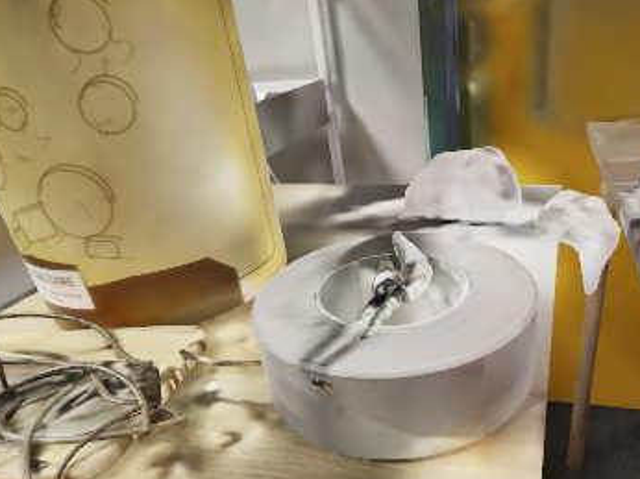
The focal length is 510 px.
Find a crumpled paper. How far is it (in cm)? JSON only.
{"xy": [444, 198], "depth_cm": 43.3}
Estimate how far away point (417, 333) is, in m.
0.22
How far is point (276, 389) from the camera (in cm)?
23.4
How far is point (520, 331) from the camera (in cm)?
21.5
